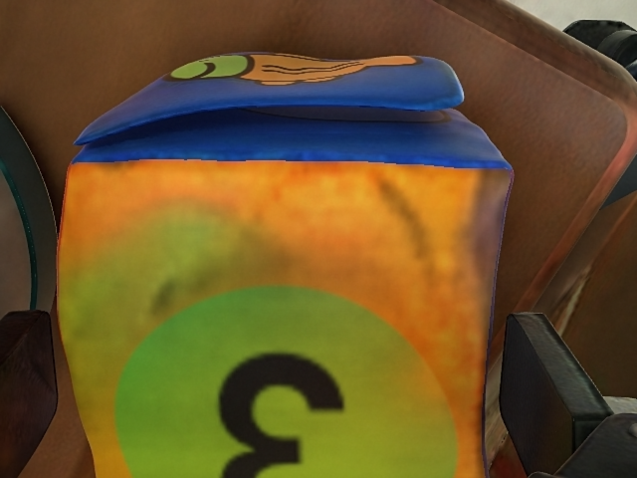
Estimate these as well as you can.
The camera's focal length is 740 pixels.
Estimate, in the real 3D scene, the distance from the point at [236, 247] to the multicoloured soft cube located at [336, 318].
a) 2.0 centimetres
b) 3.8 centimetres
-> a)
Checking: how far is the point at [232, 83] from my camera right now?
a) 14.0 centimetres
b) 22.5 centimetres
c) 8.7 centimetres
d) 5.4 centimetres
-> a)
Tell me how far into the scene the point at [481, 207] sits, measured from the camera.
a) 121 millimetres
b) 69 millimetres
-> a)
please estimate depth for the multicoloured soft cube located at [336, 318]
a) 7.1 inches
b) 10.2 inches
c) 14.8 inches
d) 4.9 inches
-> d)
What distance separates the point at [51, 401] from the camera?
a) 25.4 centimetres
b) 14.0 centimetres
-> b)
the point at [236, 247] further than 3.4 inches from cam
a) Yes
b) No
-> a)
